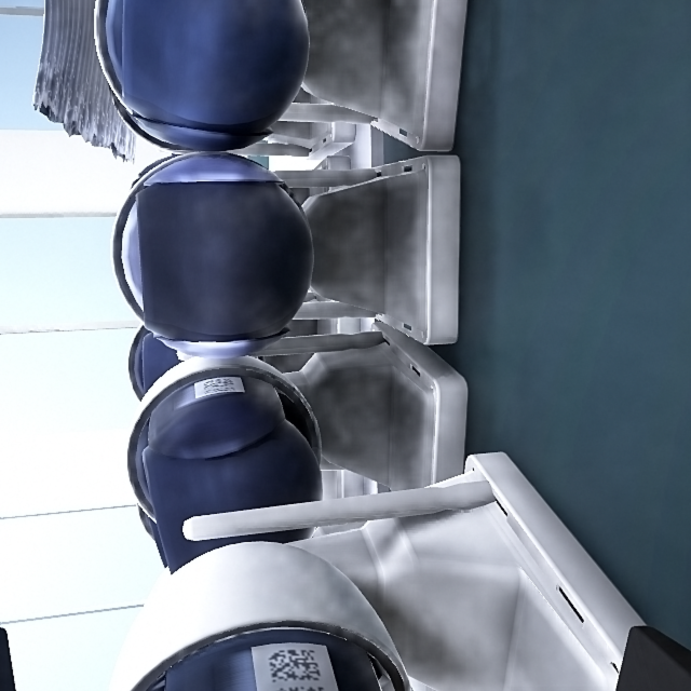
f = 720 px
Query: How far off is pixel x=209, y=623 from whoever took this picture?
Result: ~24.5 cm
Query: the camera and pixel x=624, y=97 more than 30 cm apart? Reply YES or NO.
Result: NO
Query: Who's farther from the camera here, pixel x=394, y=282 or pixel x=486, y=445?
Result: pixel x=394, y=282
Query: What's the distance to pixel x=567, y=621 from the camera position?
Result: ~26.7 cm
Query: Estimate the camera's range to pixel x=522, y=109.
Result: ~32.5 cm
